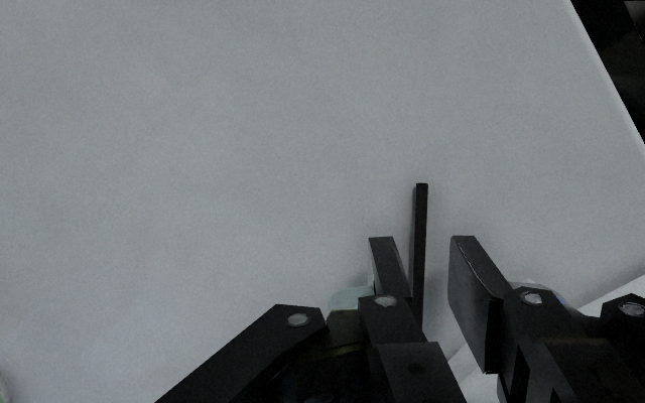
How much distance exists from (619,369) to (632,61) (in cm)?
95.3

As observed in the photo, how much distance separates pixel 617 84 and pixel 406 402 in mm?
971

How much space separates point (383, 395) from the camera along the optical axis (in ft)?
0.324

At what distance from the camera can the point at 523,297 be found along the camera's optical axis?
0.407 ft

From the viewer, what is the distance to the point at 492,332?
0.135 metres

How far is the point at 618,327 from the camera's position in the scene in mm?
116

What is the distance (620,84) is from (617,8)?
0.117 meters

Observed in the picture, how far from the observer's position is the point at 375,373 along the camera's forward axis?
0.342ft

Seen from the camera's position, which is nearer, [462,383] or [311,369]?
[311,369]

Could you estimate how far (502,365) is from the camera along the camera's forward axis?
13.6 centimetres

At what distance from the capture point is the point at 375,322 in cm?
11.5

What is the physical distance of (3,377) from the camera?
19.5cm

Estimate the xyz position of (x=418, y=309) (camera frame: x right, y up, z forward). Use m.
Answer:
(0.031, -0.034, 0.186)

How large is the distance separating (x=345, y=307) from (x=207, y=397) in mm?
45

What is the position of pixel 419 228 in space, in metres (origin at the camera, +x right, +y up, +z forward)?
(0.030, -0.008, 0.179)

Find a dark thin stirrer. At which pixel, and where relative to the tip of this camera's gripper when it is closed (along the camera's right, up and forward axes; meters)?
(417, 304), offset (0.002, -0.013, 0.015)

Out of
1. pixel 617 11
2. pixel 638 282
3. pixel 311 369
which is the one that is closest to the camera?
pixel 311 369

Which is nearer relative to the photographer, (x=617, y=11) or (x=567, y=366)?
(x=567, y=366)
